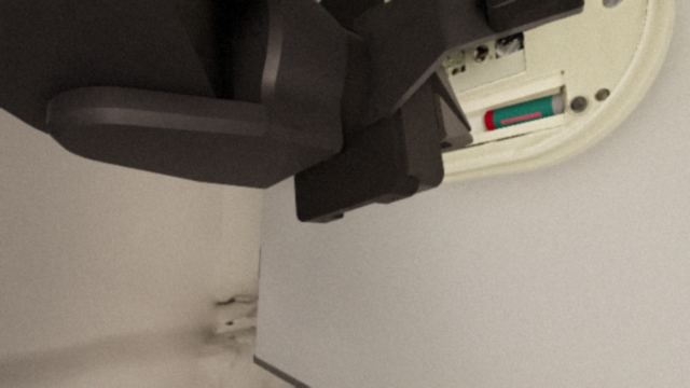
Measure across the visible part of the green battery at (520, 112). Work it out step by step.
Real size ≈ 4.7 cm
Opposite edges: (484, 122), (563, 102)
Size in the image = sqrt((563 - 484)^2 + (122 - 102)^2) = 81 px
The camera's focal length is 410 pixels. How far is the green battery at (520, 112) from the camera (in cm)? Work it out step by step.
Depth = focal length * real size / size in the image = 410 * 4.7 / 81 = 23.8 cm
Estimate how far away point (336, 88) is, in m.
0.139
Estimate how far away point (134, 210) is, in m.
0.563
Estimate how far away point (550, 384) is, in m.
0.247
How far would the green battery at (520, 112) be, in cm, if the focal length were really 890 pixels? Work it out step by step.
Depth = focal length * real size / size in the image = 890 * 4.7 / 81 = 51.6 cm
